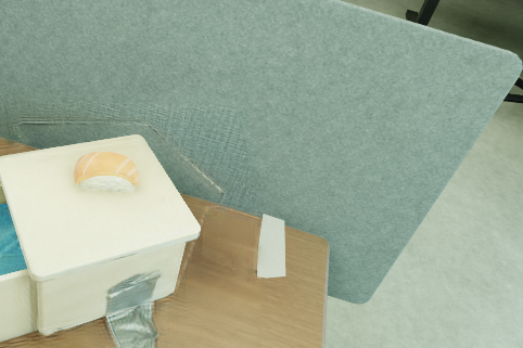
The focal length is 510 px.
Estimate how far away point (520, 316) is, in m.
1.478
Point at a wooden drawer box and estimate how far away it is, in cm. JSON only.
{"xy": [76, 285], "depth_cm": 42.9}
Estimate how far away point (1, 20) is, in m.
0.564
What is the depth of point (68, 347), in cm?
45.1
